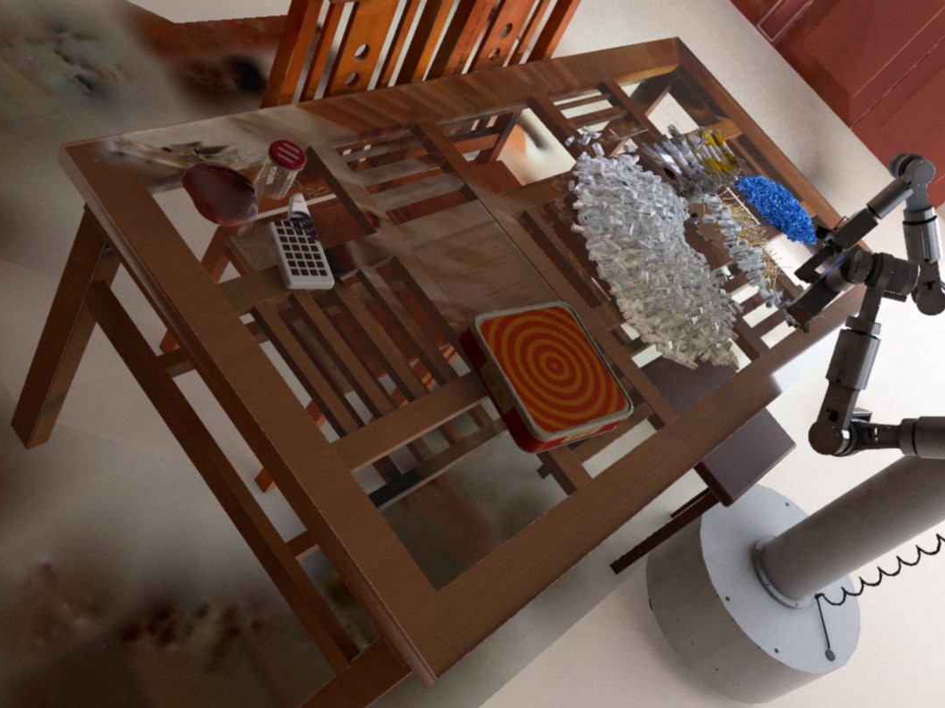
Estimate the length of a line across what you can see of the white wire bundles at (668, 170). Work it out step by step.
Physical span: about 16.6 cm
Edges: (641, 143), (692, 194)
Span in pixels = sqrt((692 - 641)^2 + (194 - 143)^2) = 72 px
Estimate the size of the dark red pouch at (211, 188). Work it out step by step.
Physical span: about 12.4 cm
Edges: (184, 171), (256, 217)
Span in pixels = sqrt((256 - 184)^2 + (217 - 171)^2) = 85 px
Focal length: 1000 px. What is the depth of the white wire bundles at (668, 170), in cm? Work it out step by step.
Distance = focal length * physical span / span in pixels = 1000 * 16.6 / 72 = 230.6 cm
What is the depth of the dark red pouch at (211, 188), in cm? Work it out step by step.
Distance = focal length * physical span / span in pixels = 1000 * 12.4 / 85 = 145.9 cm
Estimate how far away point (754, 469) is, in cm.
240.1
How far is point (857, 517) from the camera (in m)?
2.245
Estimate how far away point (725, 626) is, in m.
2.347
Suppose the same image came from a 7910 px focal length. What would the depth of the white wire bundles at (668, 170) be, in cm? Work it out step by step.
Distance = focal length * physical span / span in pixels = 7910 * 16.6 / 72 = 1823.7 cm
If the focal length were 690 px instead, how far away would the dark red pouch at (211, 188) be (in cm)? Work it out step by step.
Distance = focal length * physical span / span in pixels = 690 * 12.4 / 85 = 100.7 cm
